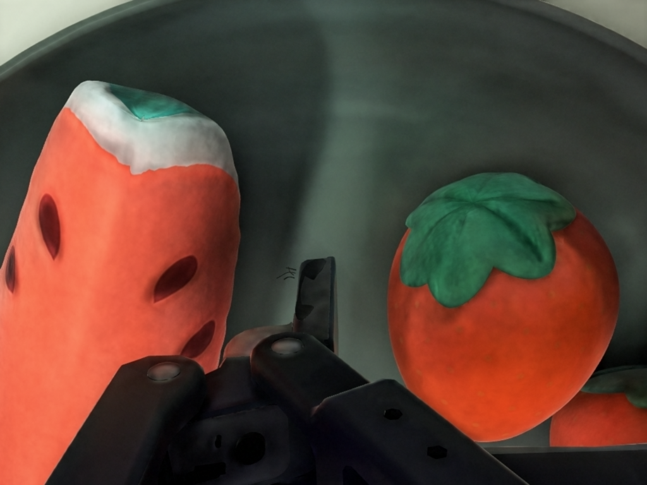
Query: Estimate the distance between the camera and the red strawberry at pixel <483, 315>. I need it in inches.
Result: 5.6in.
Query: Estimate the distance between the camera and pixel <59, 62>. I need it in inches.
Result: 5.9in.
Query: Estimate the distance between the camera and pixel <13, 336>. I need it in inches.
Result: 6.0in.
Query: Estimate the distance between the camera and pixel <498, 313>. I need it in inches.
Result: 5.5in.
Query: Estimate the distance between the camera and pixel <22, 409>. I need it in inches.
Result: 6.0in.
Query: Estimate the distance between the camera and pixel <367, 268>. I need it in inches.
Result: 7.5in.
